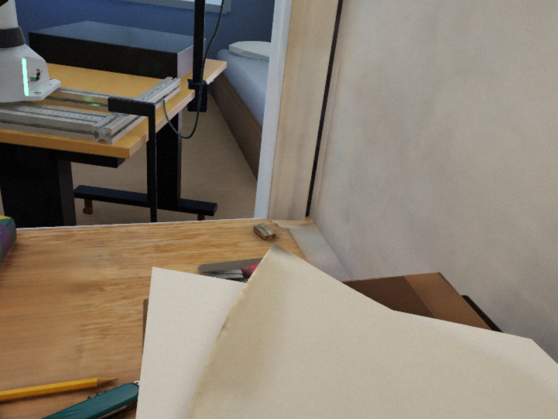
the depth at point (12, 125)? around 97.7 centimeters
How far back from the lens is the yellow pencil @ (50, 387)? around 41.6 centimeters
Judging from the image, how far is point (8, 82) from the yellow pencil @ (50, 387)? around 77.8 centimeters
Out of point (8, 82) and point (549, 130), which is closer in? point (549, 130)
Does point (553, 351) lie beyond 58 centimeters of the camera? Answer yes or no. no
